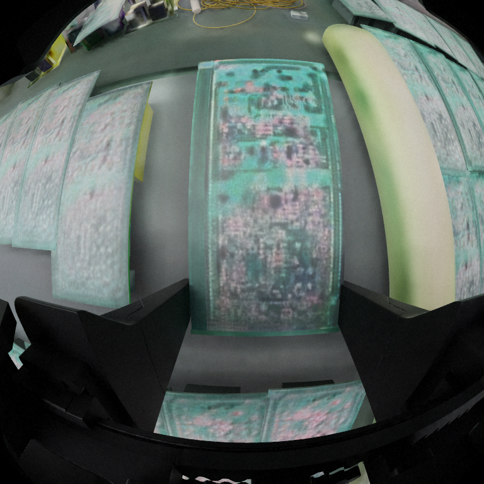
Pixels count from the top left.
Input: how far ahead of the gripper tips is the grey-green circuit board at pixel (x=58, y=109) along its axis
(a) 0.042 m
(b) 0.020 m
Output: a
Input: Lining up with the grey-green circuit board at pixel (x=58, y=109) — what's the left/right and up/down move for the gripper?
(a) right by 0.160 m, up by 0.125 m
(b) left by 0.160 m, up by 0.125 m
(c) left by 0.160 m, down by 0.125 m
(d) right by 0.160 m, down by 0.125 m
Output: b
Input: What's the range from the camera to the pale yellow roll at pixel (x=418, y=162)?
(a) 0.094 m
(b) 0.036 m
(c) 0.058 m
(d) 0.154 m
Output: a
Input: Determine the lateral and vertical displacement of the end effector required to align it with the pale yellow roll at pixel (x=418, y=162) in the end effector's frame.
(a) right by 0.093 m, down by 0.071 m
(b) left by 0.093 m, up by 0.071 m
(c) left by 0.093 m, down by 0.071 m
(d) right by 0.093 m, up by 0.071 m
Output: d
